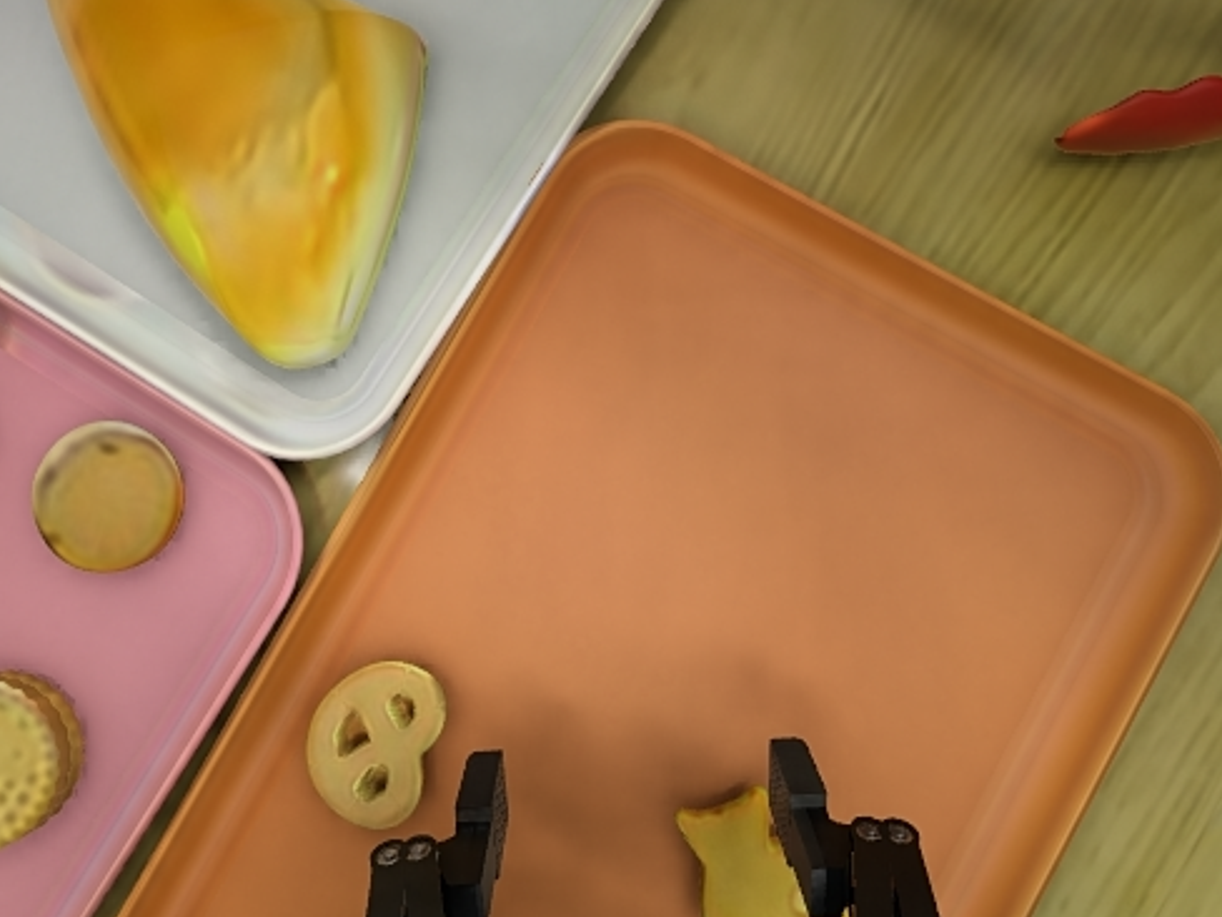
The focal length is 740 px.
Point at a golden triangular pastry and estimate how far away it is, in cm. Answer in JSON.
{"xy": [259, 73], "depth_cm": 18.5}
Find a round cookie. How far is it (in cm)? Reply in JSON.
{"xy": [93, 494], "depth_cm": 21.1}
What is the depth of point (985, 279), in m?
0.224
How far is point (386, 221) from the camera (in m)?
0.215
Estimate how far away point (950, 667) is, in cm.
21.5
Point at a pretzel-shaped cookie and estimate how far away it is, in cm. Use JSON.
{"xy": [381, 760], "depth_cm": 20.7}
